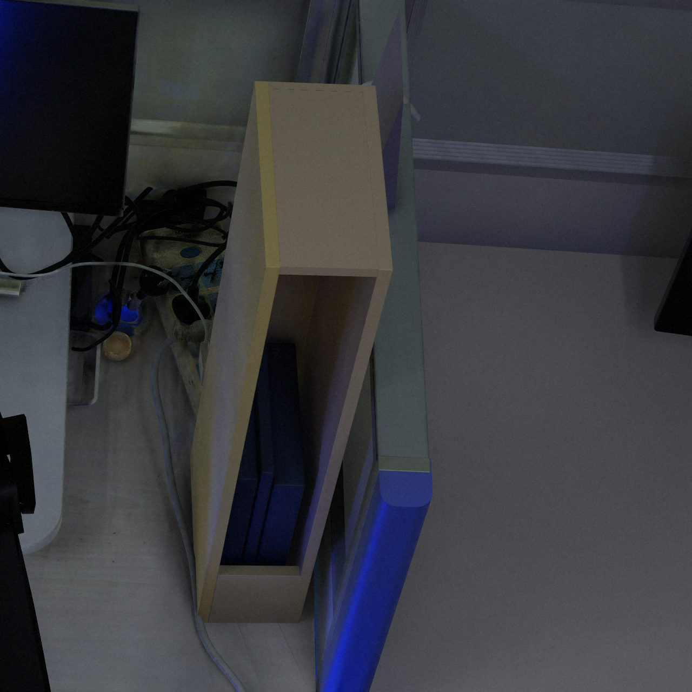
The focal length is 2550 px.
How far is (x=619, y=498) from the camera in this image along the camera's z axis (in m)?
2.724

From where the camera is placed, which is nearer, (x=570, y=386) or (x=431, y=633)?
(x=431, y=633)

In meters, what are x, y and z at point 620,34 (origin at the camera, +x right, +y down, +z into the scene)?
(0.283, -0.320, 2.620)

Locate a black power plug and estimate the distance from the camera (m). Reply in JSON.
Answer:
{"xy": [153, 281], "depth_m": 2.732}

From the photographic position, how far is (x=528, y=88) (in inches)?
105.83

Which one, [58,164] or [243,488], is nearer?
[243,488]

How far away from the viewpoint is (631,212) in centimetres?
284.7

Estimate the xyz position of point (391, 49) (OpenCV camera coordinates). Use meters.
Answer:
(0.041, -0.266, 2.288)

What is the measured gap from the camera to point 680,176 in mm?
2795

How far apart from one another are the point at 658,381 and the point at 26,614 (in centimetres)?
85.2

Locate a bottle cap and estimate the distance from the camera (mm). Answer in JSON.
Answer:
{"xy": [112, 346], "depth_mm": 2743}

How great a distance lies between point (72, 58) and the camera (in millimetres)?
2467

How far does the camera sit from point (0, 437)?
2.264 m

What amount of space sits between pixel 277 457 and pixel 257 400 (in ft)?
0.189

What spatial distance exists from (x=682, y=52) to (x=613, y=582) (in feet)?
1.825

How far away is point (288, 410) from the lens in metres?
2.448

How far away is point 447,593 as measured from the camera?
2.629 m

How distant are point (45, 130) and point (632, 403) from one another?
2.357 feet

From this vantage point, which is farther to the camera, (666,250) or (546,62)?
(666,250)
